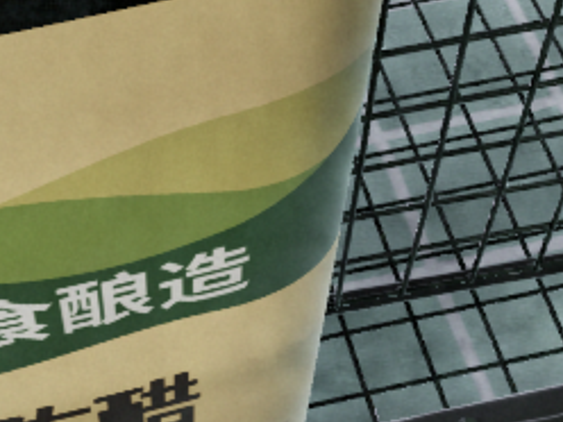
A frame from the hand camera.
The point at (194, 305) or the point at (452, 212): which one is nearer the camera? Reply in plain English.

The point at (194, 305) sits closer.

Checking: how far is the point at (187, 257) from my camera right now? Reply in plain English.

Somewhere near 10.2 cm.

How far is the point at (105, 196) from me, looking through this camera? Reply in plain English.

Roughly 9.2 cm.

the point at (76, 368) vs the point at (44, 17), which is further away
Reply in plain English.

It would be the point at (76, 368).

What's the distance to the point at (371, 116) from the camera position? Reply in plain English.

Roughly 18.8 cm.

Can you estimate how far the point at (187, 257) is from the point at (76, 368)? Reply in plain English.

That's roughly 1.7 cm.

